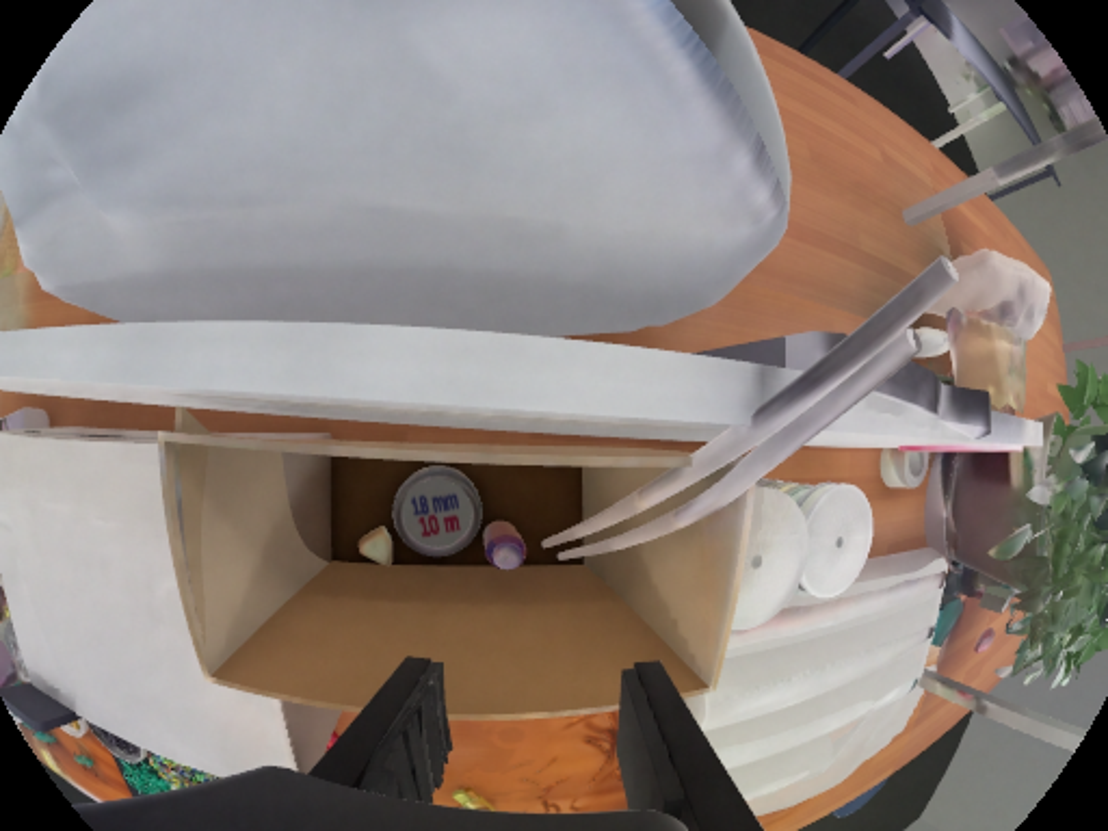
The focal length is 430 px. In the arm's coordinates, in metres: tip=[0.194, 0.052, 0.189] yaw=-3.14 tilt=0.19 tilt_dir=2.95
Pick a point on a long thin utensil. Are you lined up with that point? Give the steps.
Long thin utensil: at (656, 490)
Spot straight below the gripper: (493, 548)
Offset right in the picture ~ 0.048 m
Offset up in the picture ~ 0.050 m
Picture right, in the arm's axes = (cos(yaw), sin(yaw)) = (cos(-3.14), sin(-3.14)) = (-1.000, -0.002)
Picture up, in the arm's axes = (-sin(yaw), cos(yaw)) = (0.002, -1.000)
Move = offset right * picture right + offset up * picture up = 0.048 * (-1.000, -0.002) + 0.050 * (0.002, -1.000) = (-0.048, -0.050) m
Target = tip + move = (0.194, 0.052) + (-0.048, -0.050) = (0.146, 0.002) m
Distance to move = sqrt((-0.048)**2 + (-0.050)**2) = 0.069 m
Lined up (within 0.02 m)? 0.069 >= 0.02, so no
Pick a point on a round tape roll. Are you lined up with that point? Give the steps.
Round tape roll: at (420, 511)
Spot straight below the gripper: (493, 548)
Offset right in the picture ~ -0.047 m
Offset up in the picture ~ 0.018 m
Picture right, in the arm's axes = (cos(yaw), sin(yaw)) = (cos(-3.14), sin(-3.14)) = (-1.000, -0.002)
Picture up, in the arm's axes = (-sin(yaw), cos(yaw)) = (0.002, -1.000)
Move = offset right * picture right + offset up * picture up = -0.047 * (-1.000, -0.002) + 0.018 * (0.002, -1.000) = (0.047, -0.018) m
Target = tip + move = (0.194, 0.052) + (0.047, -0.018) = (0.241, 0.034) m
Distance to move = sqrt(0.047**2 + (-0.018)**2) = 0.050 m
Lined up (within 0.02 m)? 0.050 >= 0.02, so no
